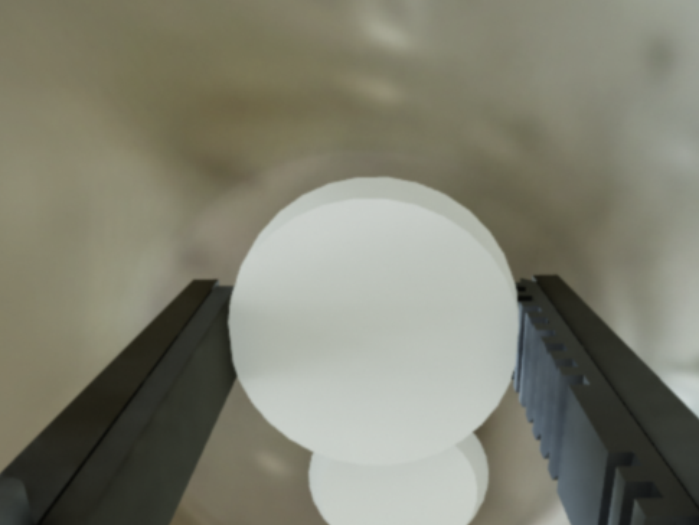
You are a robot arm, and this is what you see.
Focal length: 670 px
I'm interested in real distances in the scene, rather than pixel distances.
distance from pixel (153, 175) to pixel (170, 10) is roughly 2.7 cm
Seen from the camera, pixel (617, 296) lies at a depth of 11.7 cm.
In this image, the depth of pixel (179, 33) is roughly 9.8 cm.
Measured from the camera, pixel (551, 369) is 6.8 cm away.
